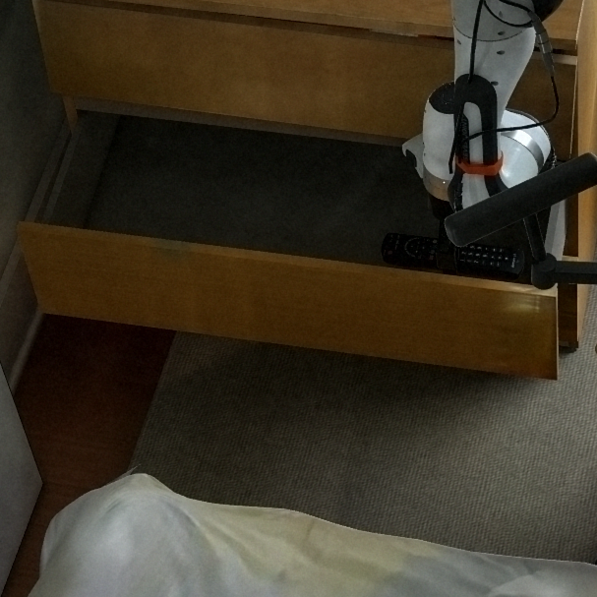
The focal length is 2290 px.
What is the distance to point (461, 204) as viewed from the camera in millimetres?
3087

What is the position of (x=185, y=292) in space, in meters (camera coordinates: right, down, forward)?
(-0.170, -0.009, 3.445)

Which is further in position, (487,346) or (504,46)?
(487,346)

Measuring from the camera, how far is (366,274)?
3.322 m

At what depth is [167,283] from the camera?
11.275ft

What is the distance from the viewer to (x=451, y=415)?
3.730 m

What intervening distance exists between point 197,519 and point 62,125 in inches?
51.14

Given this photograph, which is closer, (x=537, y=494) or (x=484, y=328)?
(x=484, y=328)

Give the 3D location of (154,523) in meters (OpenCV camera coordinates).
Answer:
(-0.175, 0.274, 2.793)

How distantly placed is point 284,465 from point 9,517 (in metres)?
0.450

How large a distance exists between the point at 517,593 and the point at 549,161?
0.792m

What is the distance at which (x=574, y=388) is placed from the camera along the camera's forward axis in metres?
3.754

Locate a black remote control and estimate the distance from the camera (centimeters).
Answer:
(507, 268), 341.2 centimeters

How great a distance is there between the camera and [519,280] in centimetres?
351.1

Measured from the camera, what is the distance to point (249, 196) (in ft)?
11.960

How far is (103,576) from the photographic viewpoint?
9.115 ft

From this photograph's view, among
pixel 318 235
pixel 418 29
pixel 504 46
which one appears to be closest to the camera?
pixel 504 46

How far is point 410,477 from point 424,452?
53mm
